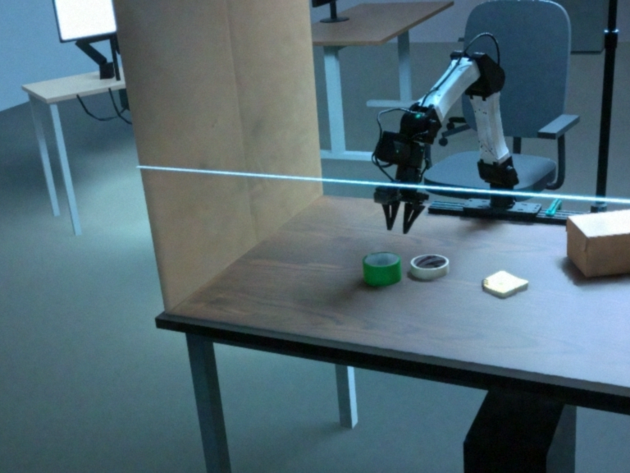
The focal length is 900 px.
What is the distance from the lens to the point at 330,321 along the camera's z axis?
6.354 ft

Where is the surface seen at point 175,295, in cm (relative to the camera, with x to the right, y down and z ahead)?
(-32.3, 13.5, 206.7)

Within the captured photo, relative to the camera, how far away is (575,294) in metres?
1.960

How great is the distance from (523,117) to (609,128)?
1.556 meters

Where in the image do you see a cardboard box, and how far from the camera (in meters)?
[614,243], 2.006 meters

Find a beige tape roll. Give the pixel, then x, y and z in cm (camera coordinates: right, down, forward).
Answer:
(422, 272), at (24.9, 8.3, 209.3)

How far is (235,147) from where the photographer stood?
224.1 cm

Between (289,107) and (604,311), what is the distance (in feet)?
3.402

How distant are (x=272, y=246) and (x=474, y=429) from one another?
691 millimetres

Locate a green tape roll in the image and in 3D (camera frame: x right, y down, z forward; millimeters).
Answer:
[386, 267], at (165, 71, 2062)

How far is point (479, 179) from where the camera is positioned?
3595mm

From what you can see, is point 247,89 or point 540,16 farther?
point 540,16

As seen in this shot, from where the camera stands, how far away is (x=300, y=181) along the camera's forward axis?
8.458ft

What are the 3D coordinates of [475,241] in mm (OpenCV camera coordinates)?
(407, 11, 2282)

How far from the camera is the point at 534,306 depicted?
192.2 cm

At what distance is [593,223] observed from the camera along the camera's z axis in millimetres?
2064

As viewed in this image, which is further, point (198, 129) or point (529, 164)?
point (529, 164)

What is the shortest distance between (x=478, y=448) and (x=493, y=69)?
900mm

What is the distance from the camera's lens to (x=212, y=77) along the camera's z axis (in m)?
2.121
